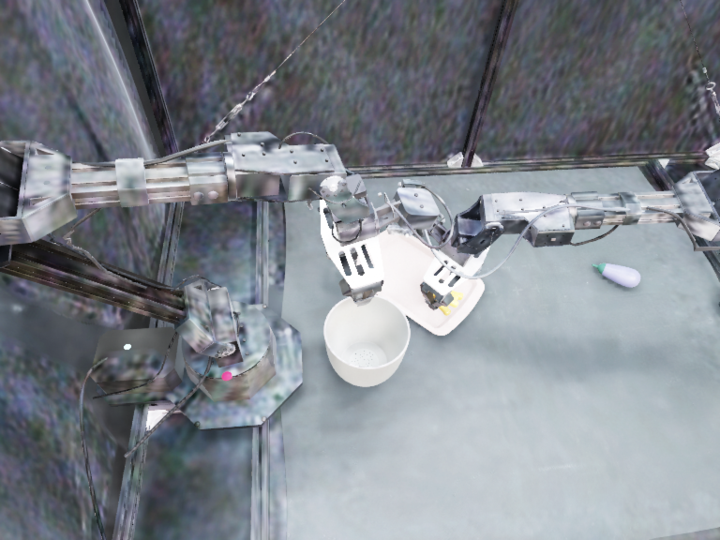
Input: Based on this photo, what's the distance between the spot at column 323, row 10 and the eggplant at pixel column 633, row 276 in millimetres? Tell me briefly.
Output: They're about 699 millimetres apart.
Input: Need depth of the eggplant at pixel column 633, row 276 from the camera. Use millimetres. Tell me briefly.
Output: Approximately 883 millimetres.
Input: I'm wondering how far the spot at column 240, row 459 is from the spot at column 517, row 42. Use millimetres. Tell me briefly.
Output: About 832 millimetres, straight-line.
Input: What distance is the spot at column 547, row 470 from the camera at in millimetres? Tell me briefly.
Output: Roughly 708 millimetres from the viewpoint.
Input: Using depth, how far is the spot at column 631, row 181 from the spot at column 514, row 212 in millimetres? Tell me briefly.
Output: Roughly 594 millimetres.
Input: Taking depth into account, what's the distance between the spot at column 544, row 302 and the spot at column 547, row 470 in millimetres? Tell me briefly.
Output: Estimated: 293 millimetres.
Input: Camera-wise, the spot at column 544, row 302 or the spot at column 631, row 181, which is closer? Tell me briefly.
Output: The spot at column 544, row 302 is nearer the lens.
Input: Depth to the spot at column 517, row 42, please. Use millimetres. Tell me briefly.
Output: That's 885 millimetres.
